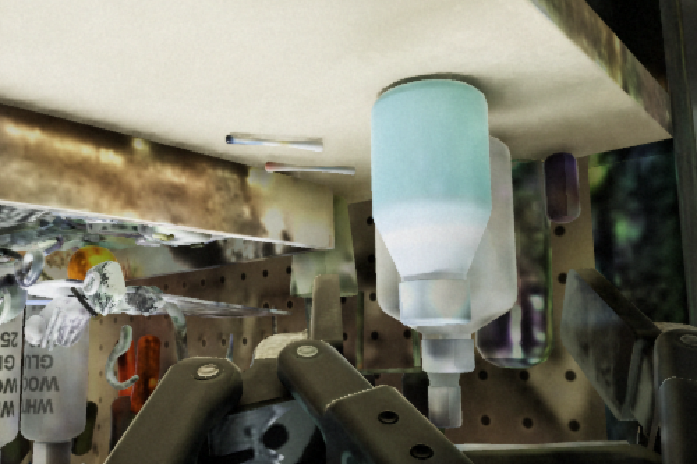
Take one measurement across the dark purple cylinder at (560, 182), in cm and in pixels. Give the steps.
Real size ≈ 3.2 cm
Endpoints: (559, 152), (563, 222)
Size in the image = √((563 - 559)² + (222 - 152)²) = 70 px
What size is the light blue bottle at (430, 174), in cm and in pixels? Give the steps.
Real size ≈ 6.4 cm
Endpoints: (428, 79), (434, 278)
Size in the image = √((434 - 428)² + (278 - 79)²) = 199 px
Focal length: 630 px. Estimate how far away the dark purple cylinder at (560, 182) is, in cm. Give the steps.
Depth = focal length · real size / size in the image = 630 · 3.2 / 70 = 28.8 cm
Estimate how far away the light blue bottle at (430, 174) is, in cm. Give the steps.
Depth = focal length · real size / size in the image = 630 · 6.4 / 199 = 20.3 cm
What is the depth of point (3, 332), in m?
0.473
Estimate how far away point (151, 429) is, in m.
0.101
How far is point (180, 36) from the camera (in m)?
0.179
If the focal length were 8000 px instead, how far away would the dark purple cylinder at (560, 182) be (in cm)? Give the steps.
Depth = focal length · real size / size in the image = 8000 · 3.2 / 70 = 365.7 cm
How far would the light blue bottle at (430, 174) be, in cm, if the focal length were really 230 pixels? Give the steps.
Depth = focal length · real size / size in the image = 230 · 6.4 / 199 = 7.4 cm
